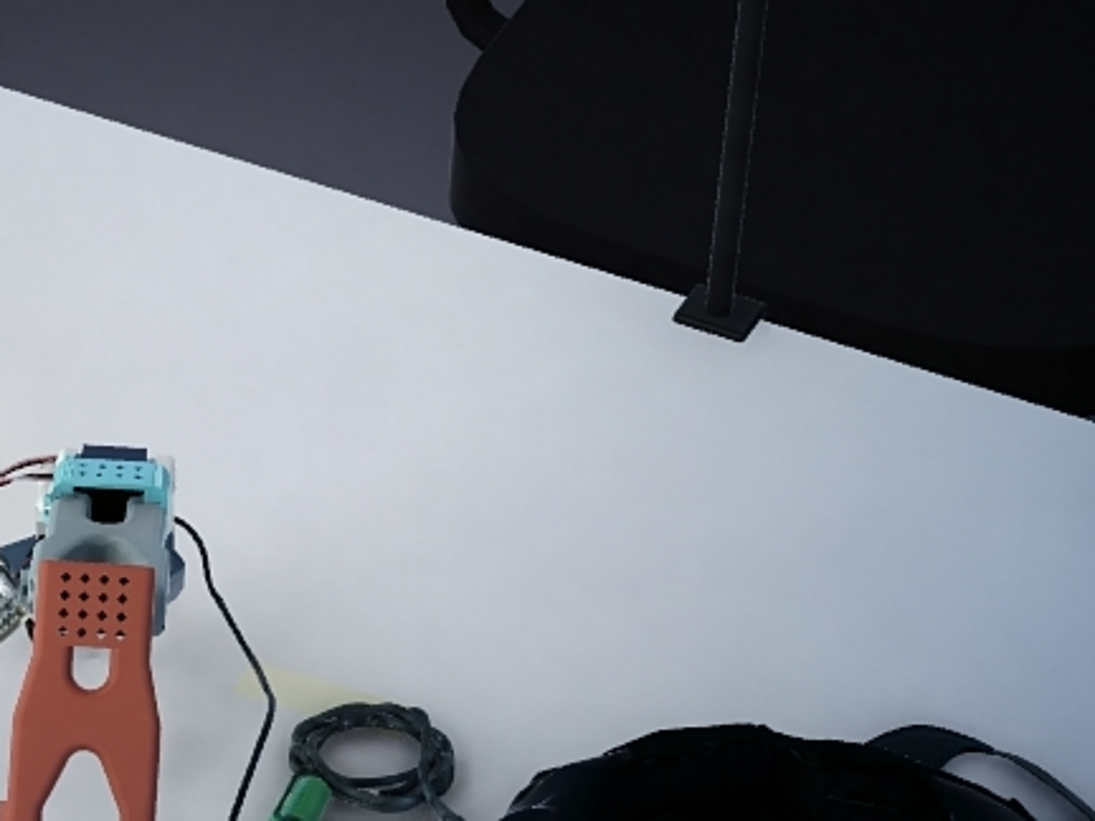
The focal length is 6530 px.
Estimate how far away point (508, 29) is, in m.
4.075
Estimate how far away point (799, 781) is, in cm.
303.3
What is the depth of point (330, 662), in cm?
310.8
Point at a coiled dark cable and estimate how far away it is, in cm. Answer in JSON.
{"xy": [351, 789], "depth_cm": 301.4}
